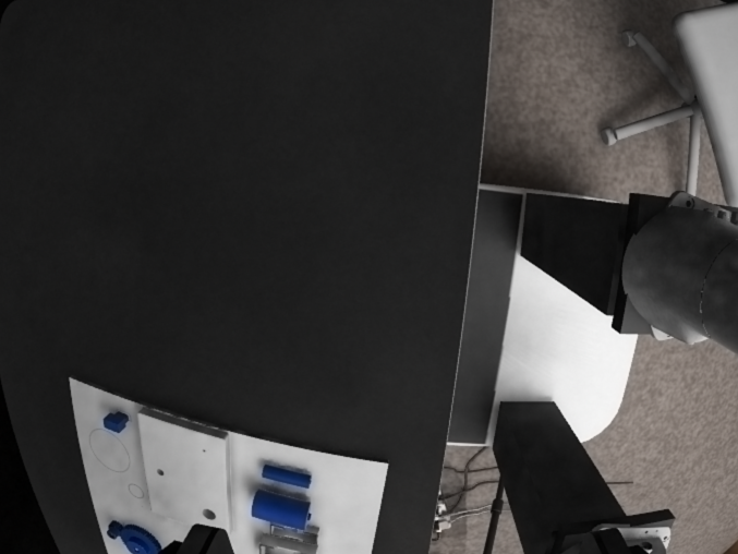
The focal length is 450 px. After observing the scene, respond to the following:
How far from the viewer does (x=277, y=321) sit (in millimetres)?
409

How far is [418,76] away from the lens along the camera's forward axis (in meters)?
0.351

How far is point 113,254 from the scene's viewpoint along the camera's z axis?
16.20 inches

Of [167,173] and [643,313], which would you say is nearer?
[167,173]

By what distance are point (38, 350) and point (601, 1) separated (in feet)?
5.151

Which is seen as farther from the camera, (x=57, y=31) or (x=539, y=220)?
(x=539, y=220)

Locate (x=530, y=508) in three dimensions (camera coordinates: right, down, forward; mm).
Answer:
(279, 427, 697)

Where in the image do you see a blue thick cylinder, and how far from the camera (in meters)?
(268, 502), 0.420 meters

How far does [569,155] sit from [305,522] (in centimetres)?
115.7

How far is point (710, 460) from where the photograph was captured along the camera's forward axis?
134.1cm

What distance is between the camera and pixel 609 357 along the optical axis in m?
0.975

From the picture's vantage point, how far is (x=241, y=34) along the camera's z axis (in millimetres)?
355

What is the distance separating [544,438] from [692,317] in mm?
587

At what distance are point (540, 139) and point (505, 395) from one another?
71.4 centimetres

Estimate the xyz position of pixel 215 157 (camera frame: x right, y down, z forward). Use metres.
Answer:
(-0.142, -0.106, 0.381)

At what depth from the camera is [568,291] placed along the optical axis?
950mm

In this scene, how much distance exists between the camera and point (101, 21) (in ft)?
1.184

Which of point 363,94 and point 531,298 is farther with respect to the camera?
point 531,298
